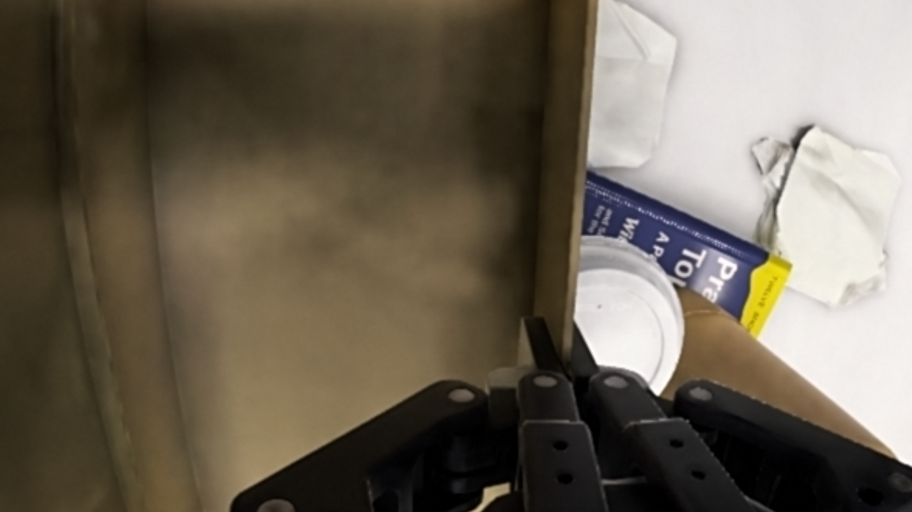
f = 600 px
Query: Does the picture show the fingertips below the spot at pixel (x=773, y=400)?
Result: no
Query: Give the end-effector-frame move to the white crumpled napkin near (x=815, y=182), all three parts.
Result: right by 24.6 cm, up by 1.8 cm, forward by 22.8 cm
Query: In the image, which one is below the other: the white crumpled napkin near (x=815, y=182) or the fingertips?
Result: the fingertips
